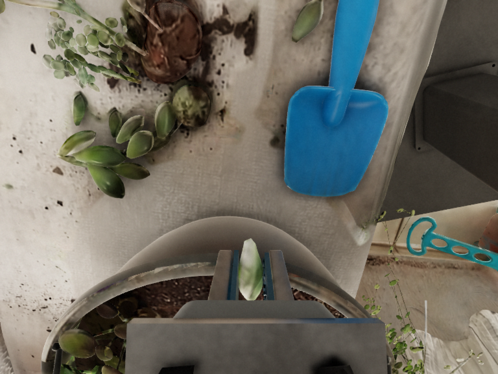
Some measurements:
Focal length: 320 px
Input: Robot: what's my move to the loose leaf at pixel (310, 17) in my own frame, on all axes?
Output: 0.04 m to the right, 0.13 m up and 0.11 m forward in the hand's frame.
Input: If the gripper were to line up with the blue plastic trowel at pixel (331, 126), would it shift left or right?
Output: Right, as far as I can tell.
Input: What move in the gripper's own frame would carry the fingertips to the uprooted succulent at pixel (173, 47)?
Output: Go 0.05 m to the left, 0.11 m up and 0.09 m forward.
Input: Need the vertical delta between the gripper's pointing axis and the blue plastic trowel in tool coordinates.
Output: Go 0.05 m up.
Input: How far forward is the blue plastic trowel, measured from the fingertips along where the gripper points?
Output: 0.12 m more.
